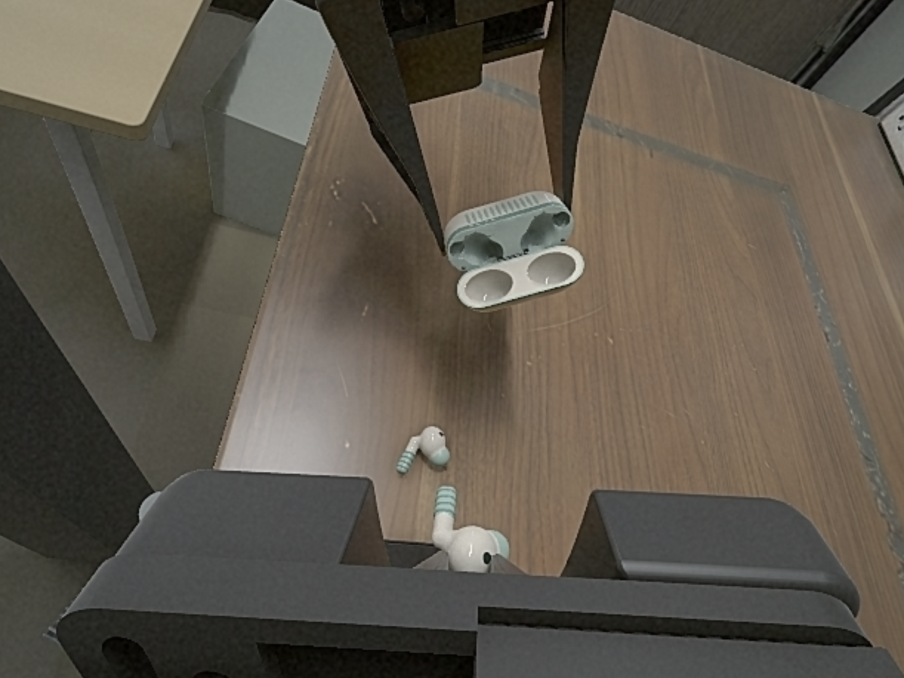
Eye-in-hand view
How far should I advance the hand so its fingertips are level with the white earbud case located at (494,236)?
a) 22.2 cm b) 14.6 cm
b

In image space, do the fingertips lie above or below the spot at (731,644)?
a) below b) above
b

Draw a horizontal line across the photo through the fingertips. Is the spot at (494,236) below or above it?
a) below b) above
b

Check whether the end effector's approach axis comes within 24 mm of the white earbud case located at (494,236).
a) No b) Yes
a

